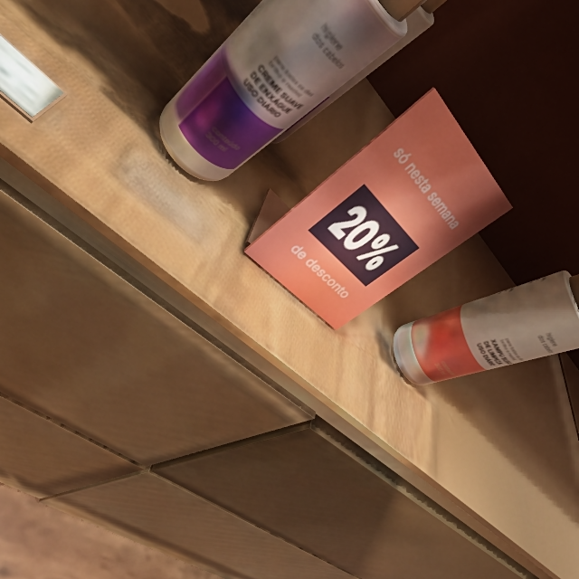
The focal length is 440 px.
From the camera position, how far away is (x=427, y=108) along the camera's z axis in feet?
0.816

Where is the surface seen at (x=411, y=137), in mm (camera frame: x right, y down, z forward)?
(71, -89, 258)

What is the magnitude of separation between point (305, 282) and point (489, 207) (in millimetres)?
132

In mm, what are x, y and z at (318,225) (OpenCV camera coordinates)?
(19, -42, 288)

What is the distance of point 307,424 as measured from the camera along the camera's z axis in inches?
13.88

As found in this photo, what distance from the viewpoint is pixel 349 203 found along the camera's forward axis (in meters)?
0.280

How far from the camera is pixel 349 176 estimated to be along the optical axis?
0.270m

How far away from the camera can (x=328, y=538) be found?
542mm

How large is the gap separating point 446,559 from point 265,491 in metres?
0.245

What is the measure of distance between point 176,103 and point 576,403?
0.927 m

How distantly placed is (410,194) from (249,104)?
0.114 metres

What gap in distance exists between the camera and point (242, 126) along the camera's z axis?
0.247 meters

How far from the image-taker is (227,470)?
44.0 cm

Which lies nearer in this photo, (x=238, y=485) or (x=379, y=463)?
(x=379, y=463)

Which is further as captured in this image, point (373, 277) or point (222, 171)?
point (373, 277)

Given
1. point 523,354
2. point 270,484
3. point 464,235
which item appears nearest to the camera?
point 464,235

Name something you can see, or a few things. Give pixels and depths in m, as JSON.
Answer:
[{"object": "coral band bottle", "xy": [432, 347], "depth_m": 0.370}, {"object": "purple band bottle", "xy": [208, 128], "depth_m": 0.252}, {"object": "sign", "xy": [399, 191], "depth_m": 0.278}]

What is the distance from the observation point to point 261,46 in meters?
0.218
